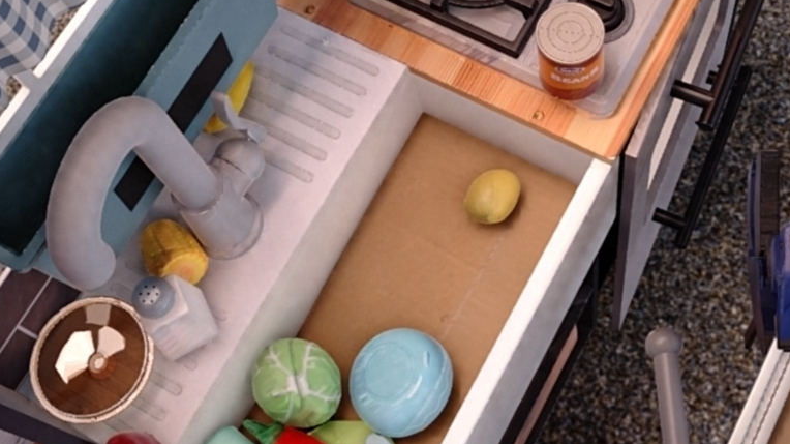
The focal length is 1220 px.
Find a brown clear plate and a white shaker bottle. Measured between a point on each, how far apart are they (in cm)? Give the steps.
Brown clear plate: pixel (105, 370), depth ≈ 78.9 cm
White shaker bottle: pixel (182, 336), depth ≈ 77.7 cm
Offset across the image ≈ 5.7 cm
Depth offset = 78.9 − 77.7 = 1.2 cm
Total distance = √(offset across the image² + depth offset²) = √(5.7² + 1.2²) = 5.8 cm
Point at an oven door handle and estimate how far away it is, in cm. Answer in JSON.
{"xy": [681, 102], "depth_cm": 115.7}
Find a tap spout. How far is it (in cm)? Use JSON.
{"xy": [83, 250], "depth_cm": 62.6}
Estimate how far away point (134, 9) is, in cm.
73.7
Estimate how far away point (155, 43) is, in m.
0.78
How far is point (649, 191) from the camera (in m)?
1.13
